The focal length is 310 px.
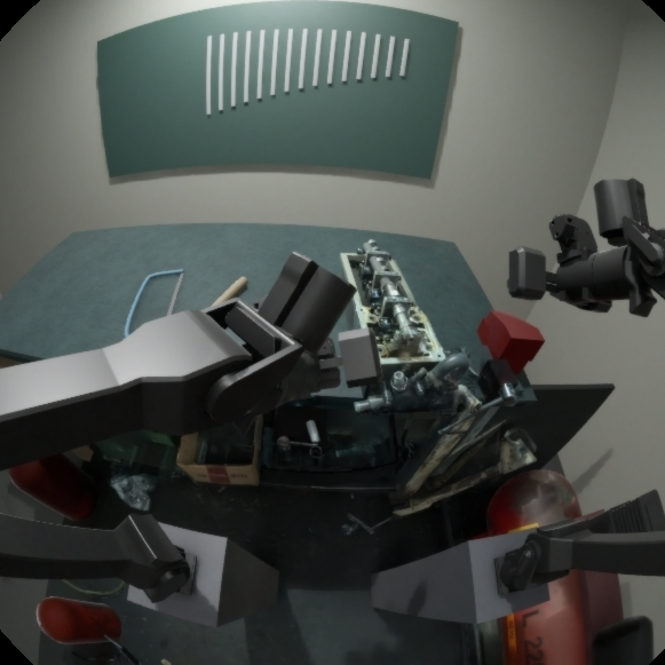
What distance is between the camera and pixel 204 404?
0.552ft

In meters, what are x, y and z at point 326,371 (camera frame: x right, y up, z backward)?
(-0.006, -0.043, -0.344)

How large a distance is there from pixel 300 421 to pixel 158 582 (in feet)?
2.820

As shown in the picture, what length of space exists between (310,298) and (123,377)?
5.37 inches

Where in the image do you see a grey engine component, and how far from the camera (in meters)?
(458, 364), 0.472 meters

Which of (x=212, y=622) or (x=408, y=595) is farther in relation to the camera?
(x=408, y=595)

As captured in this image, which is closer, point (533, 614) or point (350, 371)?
point (350, 371)

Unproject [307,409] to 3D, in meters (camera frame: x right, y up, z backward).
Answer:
(-0.093, -0.280, -1.109)

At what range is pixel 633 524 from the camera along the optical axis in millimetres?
395

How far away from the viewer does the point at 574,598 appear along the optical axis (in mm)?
441

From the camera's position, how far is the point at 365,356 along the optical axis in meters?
0.324

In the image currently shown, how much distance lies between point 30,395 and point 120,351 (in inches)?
2.36

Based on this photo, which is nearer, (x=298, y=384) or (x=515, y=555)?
(x=298, y=384)

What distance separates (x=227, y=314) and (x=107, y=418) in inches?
4.94

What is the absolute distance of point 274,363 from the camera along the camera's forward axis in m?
0.189

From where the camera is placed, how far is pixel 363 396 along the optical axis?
563mm

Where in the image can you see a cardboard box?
(242, 470)

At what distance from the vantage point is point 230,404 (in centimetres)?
17.5

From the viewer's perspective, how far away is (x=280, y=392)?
0.229 meters
